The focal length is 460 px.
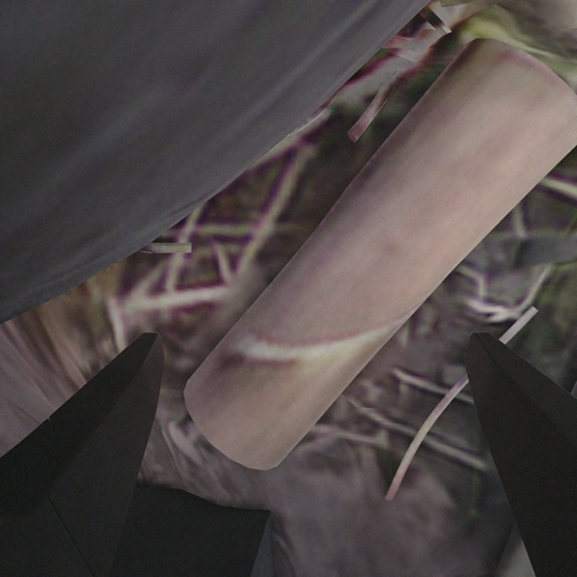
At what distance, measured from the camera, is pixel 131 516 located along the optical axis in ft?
0.57

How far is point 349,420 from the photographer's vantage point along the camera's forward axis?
167mm

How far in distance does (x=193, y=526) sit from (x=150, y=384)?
8.4cm

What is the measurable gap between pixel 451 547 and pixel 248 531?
0.07 m

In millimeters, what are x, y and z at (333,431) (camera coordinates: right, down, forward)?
(16, 52, 168)

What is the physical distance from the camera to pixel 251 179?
0.494ft

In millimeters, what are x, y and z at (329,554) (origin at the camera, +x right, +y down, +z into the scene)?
(15, 100, 172)

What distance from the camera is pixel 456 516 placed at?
159mm

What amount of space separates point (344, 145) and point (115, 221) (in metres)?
0.10

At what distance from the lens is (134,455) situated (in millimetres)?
104

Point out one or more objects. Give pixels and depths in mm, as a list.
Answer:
- short tube (358,245): 120 mm
- thin pale strand (391,490): 165 mm

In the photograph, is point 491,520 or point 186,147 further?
point 491,520

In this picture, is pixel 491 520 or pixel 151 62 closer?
pixel 151 62

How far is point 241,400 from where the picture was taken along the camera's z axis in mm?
129

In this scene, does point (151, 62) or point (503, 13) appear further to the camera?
point (503, 13)

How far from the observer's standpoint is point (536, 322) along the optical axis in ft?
0.49

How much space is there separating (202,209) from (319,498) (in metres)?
0.11

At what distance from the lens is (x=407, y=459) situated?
161 mm
